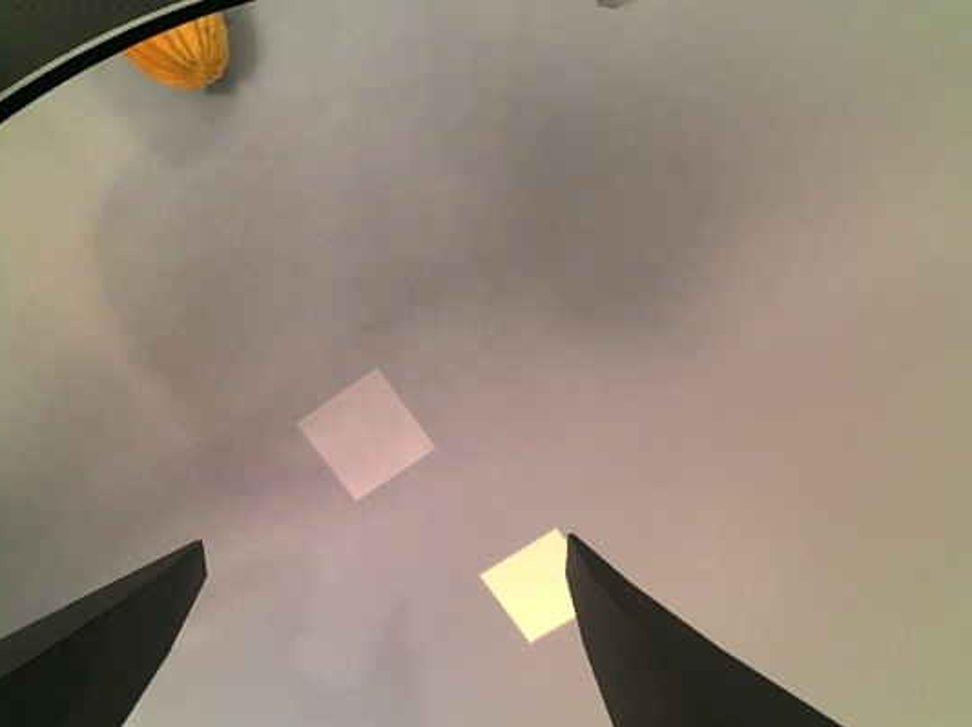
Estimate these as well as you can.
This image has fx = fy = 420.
Operator: Tell me whether point column 484, row 423 is left or right of the end effector.
[A] right
[B] left
Robot: [A] right
Operator: Tell me the gap between the fingertips and point column 717, row 472.
[A] 33.3 centimeters
[B] 47.0 centimeters
[C] 23.5 centimeters
Robot: [C] 23.5 centimeters
Operator: What forward distance along the gripper's axis separates the fingertips from point column 613, row 416?
[A] 15.0 centimeters
[B] 31.9 centimeters
Robot: [A] 15.0 centimeters
Operator: How much further along its pointing direction must the tool tip go to reach the level of point column 484, row 423?
[A] 24.7 centimeters
[B] 15.2 centimeters
Robot: [B] 15.2 centimeters
Operator: How much lateral travel brings the tool tip in line with point column 613, row 416?
[A] 11.2 centimeters left
[B] 11.2 centimeters right
Robot: [B] 11.2 centimeters right
